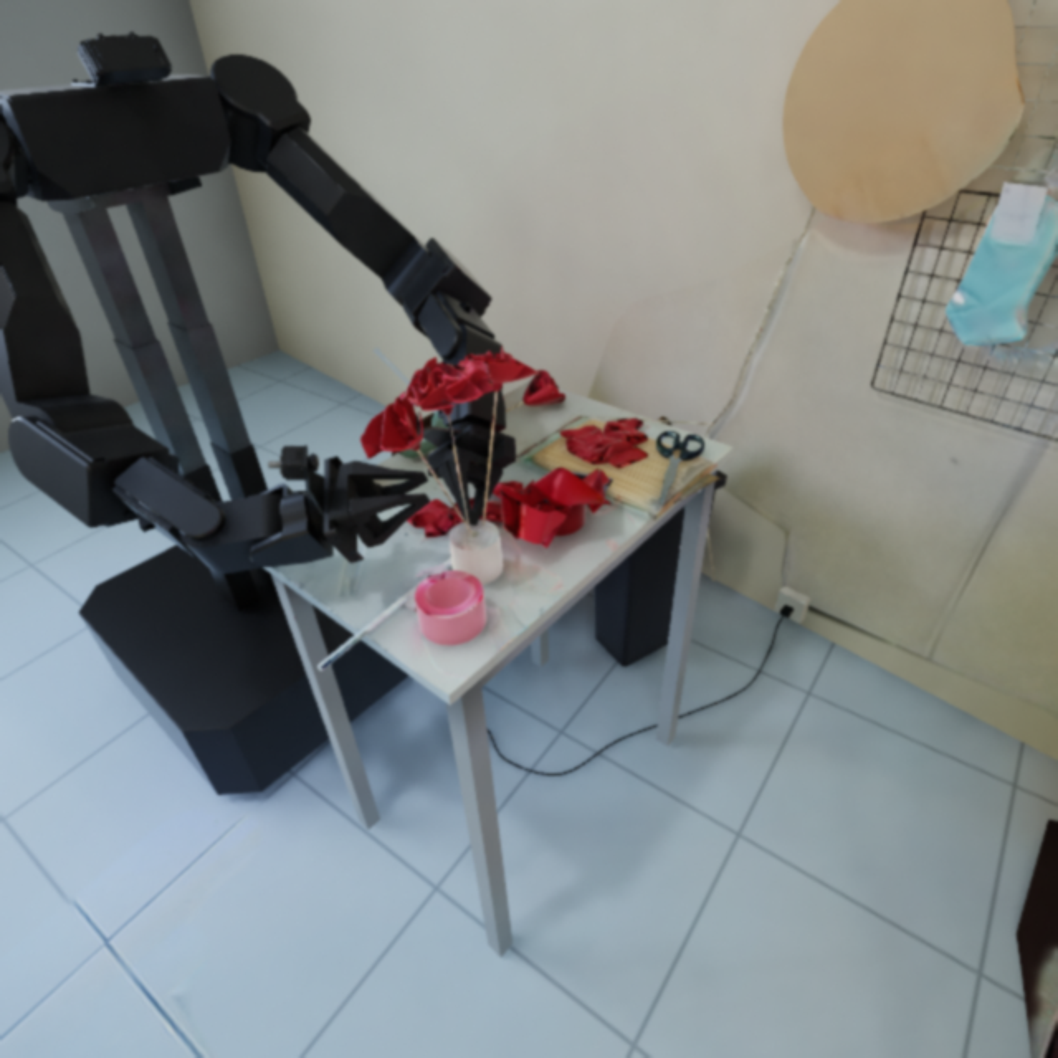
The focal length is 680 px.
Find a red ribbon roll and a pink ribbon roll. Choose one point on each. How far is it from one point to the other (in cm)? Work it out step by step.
Red ribbon roll: pixel (541, 501), depth ~ 86.0 cm
Pink ribbon roll: pixel (470, 597), depth ~ 72.3 cm
Offset across the image ~ 13.3 cm
Depth offset = 86.0 - 72.3 = 13.7 cm
Distance = sqrt(offset across the image**2 + depth offset**2) = sqrt(13.3**2 + 13.7**2) = 19.1 cm
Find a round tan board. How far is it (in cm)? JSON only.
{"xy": [870, 81], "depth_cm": 103.3}
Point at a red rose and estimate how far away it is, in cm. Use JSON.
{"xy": [402, 428], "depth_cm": 66.3}
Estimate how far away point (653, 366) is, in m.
1.669
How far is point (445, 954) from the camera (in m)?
1.137
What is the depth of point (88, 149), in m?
0.866
